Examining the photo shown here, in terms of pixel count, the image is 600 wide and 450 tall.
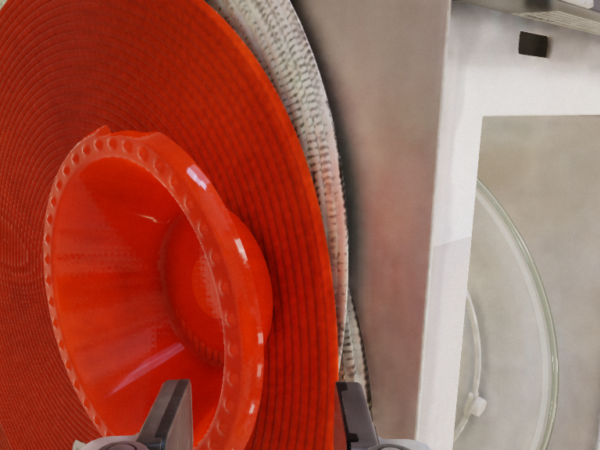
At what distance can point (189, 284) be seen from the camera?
0.305m

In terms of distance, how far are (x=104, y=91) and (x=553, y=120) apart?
0.294 metres

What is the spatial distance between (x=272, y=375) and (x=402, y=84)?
13.1 cm

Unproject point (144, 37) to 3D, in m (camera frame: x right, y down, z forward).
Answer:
(-0.073, -0.089, 0.302)

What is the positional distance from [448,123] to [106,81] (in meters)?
0.189

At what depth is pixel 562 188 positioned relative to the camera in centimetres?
44.2

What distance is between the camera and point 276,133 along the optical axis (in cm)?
25.9

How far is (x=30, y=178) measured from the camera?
1.337 feet

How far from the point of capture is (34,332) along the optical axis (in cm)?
43.3

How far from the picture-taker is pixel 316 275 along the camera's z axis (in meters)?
0.251

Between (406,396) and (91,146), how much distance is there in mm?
159

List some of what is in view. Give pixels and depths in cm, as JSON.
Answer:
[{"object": "red round bowl", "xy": [145, 202], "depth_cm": 29.4}]

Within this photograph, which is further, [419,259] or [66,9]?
[66,9]

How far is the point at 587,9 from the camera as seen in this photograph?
226 mm

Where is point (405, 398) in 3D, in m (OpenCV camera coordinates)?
(0.040, 0.066, 0.244)

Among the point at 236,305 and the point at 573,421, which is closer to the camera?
the point at 236,305

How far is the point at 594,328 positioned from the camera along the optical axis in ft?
1.439

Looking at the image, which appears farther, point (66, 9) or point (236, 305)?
point (66, 9)
